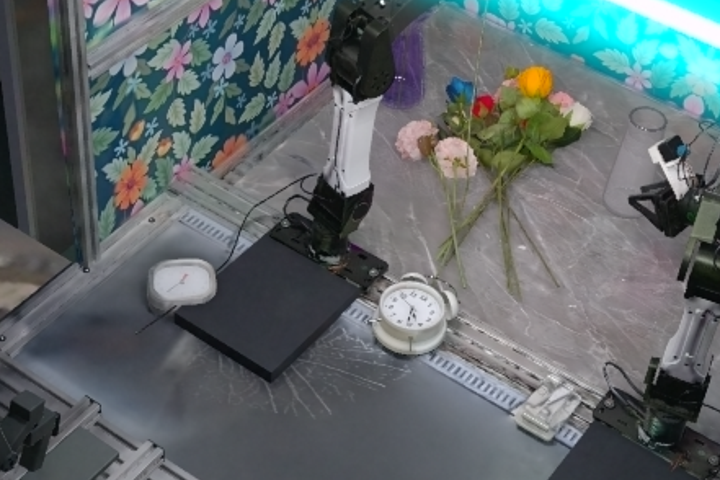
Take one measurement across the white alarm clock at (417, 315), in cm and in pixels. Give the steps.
True span: about 11.8 cm
Endpoints: (382, 293), (445, 333)
Span in pixels = sqrt((445 - 382)^2 + (333 - 293)^2) = 75 px
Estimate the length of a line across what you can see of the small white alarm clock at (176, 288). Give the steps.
True span: about 10.7 cm
Endpoints: (146, 288), (215, 288)
Span in pixels = 215 - 146 = 69 px
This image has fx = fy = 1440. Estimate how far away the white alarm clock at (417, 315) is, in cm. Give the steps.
Distance from the camera = focal length * true span / span in pixels = 1440 * 11.8 / 75 = 226.6 cm
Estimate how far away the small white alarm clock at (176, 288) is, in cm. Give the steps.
Distance from the camera = focal length * true span / span in pixels = 1440 * 10.7 / 69 = 223.3 cm
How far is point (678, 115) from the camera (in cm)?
276.2
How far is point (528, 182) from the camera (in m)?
2.578
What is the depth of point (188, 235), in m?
2.413
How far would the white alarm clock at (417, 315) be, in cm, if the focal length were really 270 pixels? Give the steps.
Distance from the camera = focal length * true span / span in pixels = 270 * 11.8 / 75 = 42.5 cm
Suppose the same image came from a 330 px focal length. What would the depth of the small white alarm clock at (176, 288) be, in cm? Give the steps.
Distance from the camera = focal length * true span / span in pixels = 330 * 10.7 / 69 = 51.2 cm
